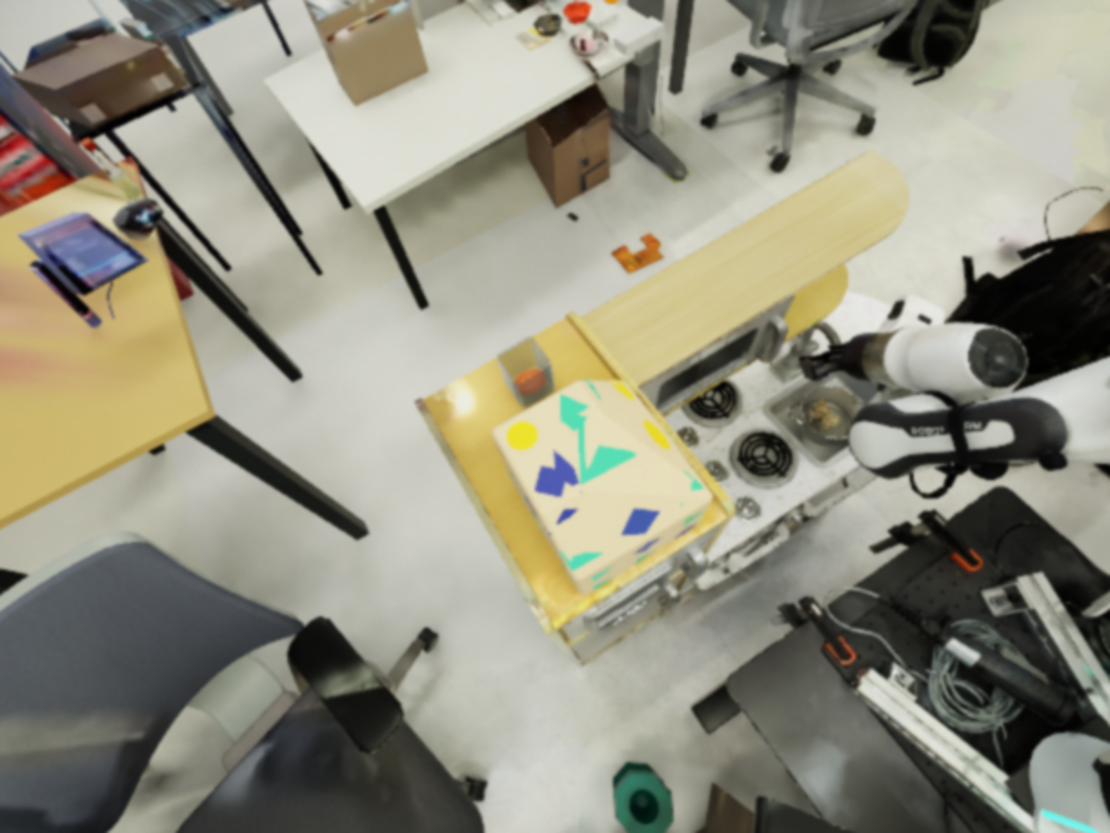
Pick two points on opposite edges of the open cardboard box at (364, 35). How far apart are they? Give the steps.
Physical size ≈ 30.7 cm
Opposite edges: (325, 53), (413, 14)
Apparent size = sqrt((413 - 325)^2 + (53 - 14)^2) = 96 px
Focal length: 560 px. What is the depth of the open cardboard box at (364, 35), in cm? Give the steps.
Distance = focal length * physical size / apparent size = 560 * 30.7 / 96 = 179.1 cm
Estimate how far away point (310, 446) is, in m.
2.02
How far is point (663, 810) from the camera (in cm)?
123.5
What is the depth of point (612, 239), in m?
2.25
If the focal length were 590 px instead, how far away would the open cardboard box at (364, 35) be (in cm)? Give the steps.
Distance = focal length * physical size / apparent size = 590 * 30.7 / 96 = 188.7 cm
